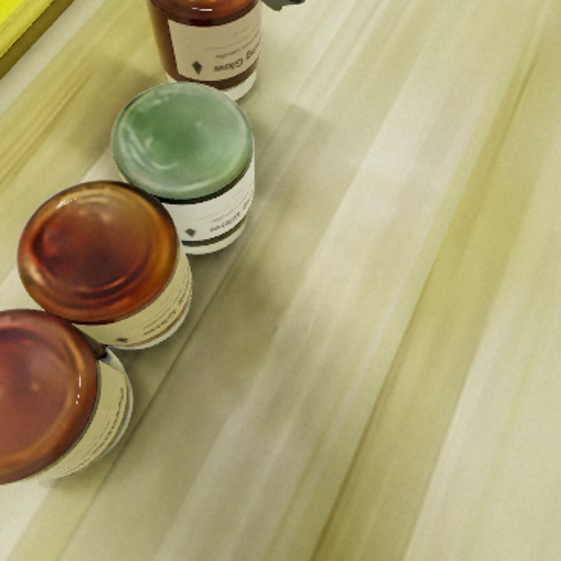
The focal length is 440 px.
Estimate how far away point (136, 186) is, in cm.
18.4
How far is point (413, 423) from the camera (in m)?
0.22
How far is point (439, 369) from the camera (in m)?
0.23
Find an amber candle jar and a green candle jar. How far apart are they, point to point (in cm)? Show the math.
Amber candle jar: at (105, 281), depth ~ 16.9 cm
Green candle jar: at (182, 150), depth ~ 19.1 cm
Gap in the image plane ~ 6.2 cm
Depth gap = 19.1 - 16.9 = 2.2 cm
Distance = sqrt(gap in the image plane**2 + depth gap**2) = sqrt(6.2**2 + 2.2**2) = 6.6 cm
